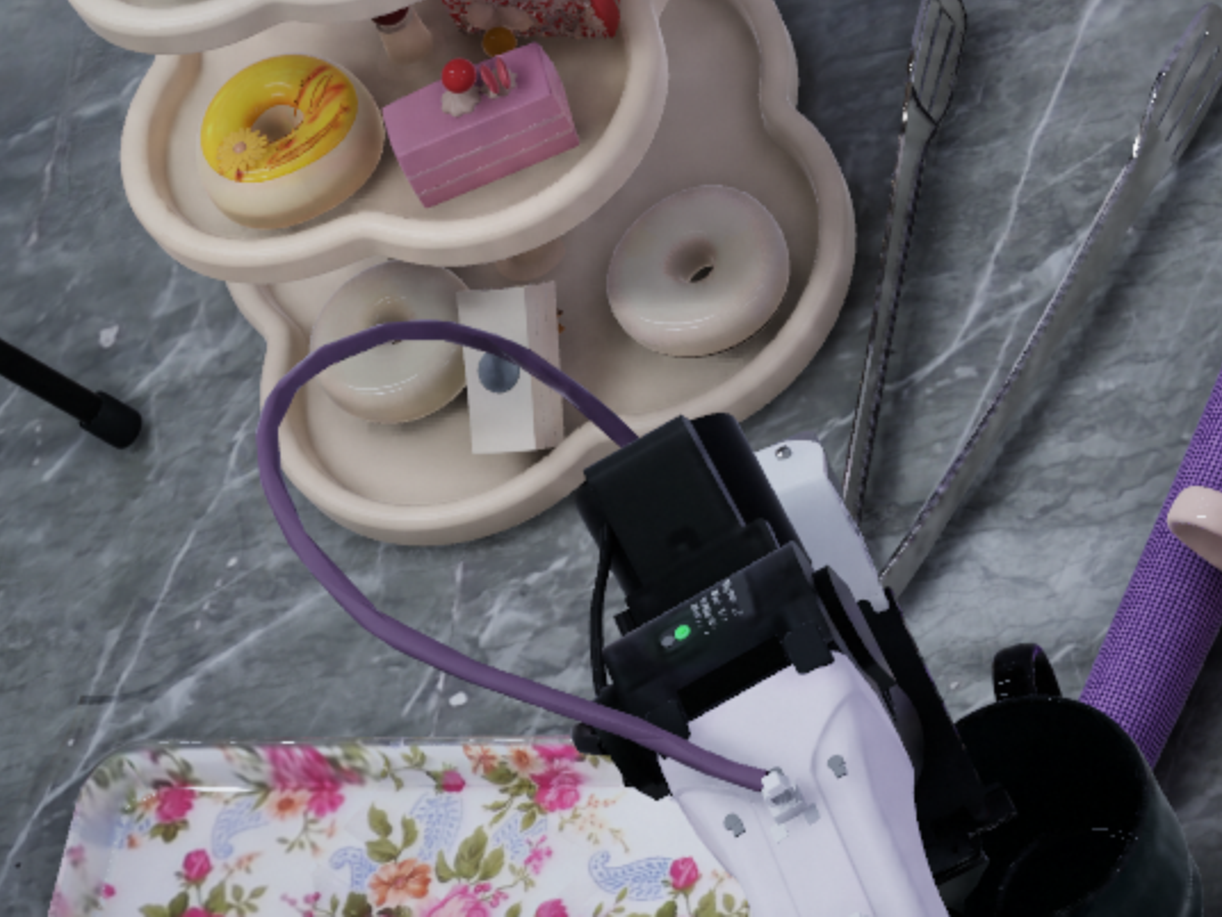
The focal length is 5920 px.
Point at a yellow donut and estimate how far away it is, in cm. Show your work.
Pixel: (263, 147)
Edge pixels: (200, 181), (371, 96)
Size in the image = √((371 − 200)² + (181 − 96)²) = 191 px
Actual size ≈ 7.2 cm
Distance from the camera = focal length × actual size / size in the image = 5920 × 7.2 / 191 = 223.2 cm
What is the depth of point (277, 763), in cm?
227.3
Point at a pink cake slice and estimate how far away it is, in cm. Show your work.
Pixel: (475, 133)
Edge pixels: (394, 153), (562, 83)
Size in the image = √((562 − 394)² + (153 − 83)²) = 182 px
Actual size ≈ 7.0 cm
Distance from the camera = focal length × actual size / size in the image = 5920 × 7.0 / 182 = 227.7 cm
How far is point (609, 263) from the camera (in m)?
2.359
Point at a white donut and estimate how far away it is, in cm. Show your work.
Pixel: (664, 309)
Edge pixels: (615, 315), (781, 232)
Size in the image = √((781 − 615)² + (315 − 232)²) = 186 px
Actual size ≈ 7.3 cm
Distance from the camera = focal length × actual size / size in the image = 5920 × 7.3 / 186 = 232.3 cm
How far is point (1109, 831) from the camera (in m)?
2.081
